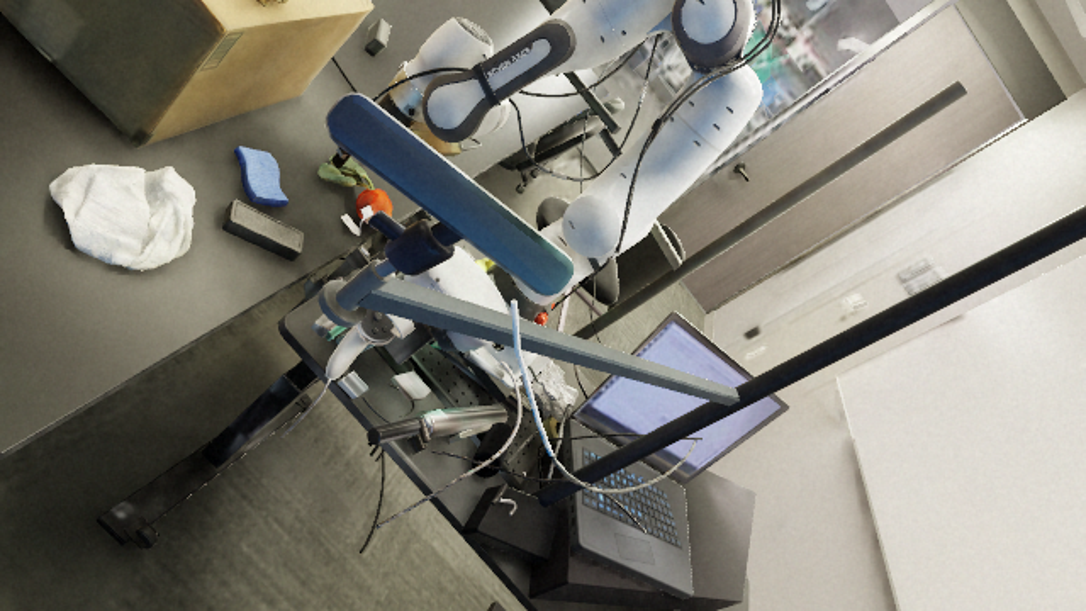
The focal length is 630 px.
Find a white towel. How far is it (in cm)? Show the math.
Location: (134, 221)
Edge pixels: (120, 264), (122, 166)
Size in pixels = √((122 - 120)² + (264 - 166)²) = 98 px
Actual size ≈ 13.7 cm
Distance = focal length · actual size / size in pixels = 630 · 13.7 / 98 = 88.1 cm
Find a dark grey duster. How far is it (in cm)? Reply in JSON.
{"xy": [251, 219], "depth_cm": 102.3}
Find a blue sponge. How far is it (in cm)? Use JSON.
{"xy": [253, 172], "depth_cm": 110.5}
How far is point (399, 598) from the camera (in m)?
1.753
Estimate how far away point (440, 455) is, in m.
1.029
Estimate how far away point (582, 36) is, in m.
0.901
